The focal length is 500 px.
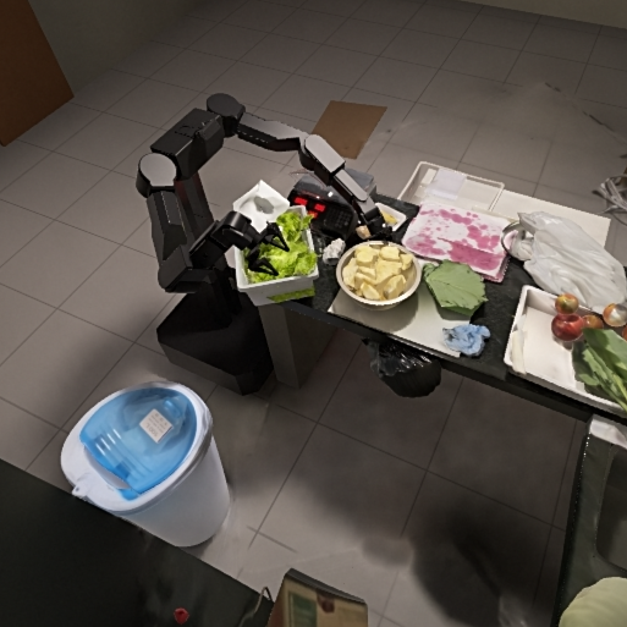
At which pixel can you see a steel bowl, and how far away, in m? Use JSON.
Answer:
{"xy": [412, 274], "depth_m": 1.784}

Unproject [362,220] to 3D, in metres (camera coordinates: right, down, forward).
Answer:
(0.184, -0.348, 1.881)

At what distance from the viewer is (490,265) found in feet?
6.142

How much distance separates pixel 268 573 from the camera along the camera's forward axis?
2.152 m

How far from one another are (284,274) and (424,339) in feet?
1.761

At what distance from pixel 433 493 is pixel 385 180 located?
232.1cm

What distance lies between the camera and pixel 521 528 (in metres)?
2.175

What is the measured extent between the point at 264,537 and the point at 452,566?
2.790 ft

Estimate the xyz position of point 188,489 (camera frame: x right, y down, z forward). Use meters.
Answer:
(-0.450, 0.636, 1.799)

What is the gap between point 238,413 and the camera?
2.639 meters

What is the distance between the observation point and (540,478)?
2.304 m

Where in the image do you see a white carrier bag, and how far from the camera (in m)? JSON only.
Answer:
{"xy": [589, 280], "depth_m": 1.679}

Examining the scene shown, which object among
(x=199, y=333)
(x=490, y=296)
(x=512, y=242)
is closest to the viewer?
(x=490, y=296)

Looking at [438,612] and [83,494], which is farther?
[438,612]

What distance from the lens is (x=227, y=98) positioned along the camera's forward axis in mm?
1909

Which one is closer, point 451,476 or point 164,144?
point 164,144

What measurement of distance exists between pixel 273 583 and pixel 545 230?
182.6 centimetres

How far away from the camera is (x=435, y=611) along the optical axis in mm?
2006

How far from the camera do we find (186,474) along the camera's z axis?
1.709 meters

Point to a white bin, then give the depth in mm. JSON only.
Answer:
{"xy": [143, 432], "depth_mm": 1771}
